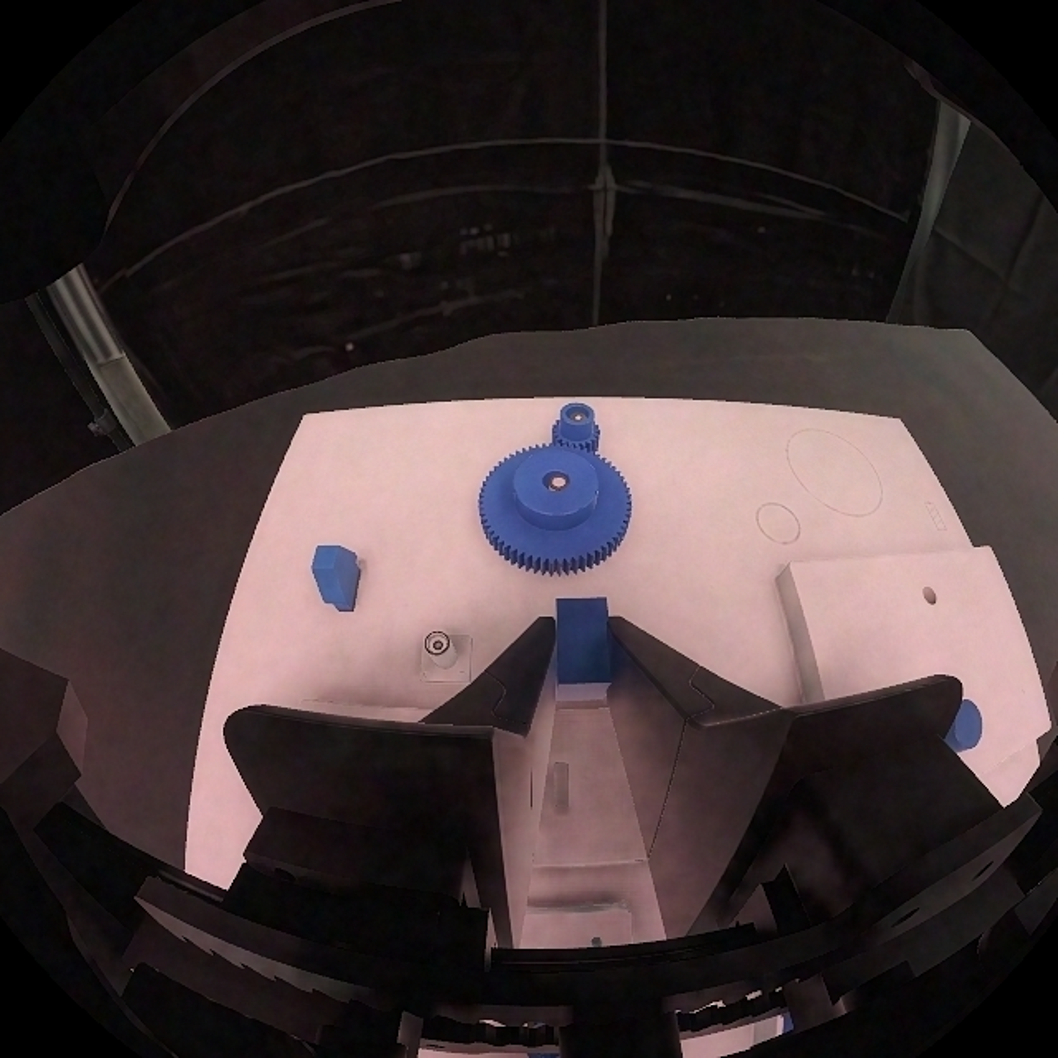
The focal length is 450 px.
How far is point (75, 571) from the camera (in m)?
0.184
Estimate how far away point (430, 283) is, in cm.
61.6
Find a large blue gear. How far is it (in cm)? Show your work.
Position in the image: (516, 516)
Edge pixels: (479, 494), (628, 523)
Apparent span = √((628 - 479)² + (523 - 494)²) = 152 px
Actual span ≈ 6.1 cm
Depth = focal length · actual span / apparent span = 450 · 6.1 / 152 = 18.1 cm
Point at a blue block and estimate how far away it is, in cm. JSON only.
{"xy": [341, 571], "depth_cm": 15.2}
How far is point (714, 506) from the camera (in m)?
0.189
